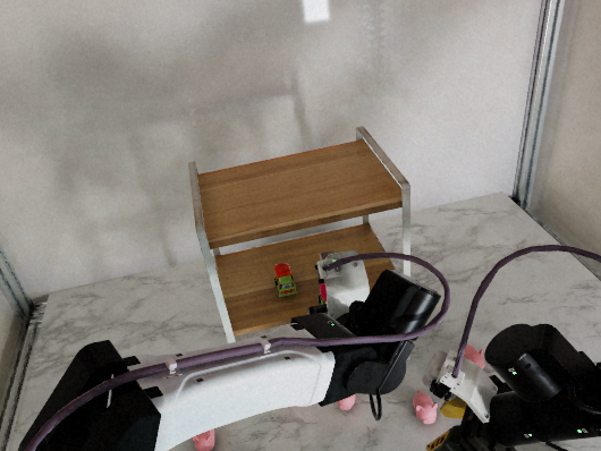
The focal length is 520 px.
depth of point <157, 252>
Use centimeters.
117.8 cm
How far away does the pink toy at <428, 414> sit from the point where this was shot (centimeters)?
81.2 cm
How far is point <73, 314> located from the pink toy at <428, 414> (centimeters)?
75.1 cm
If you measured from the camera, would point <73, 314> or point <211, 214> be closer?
point <211, 214>
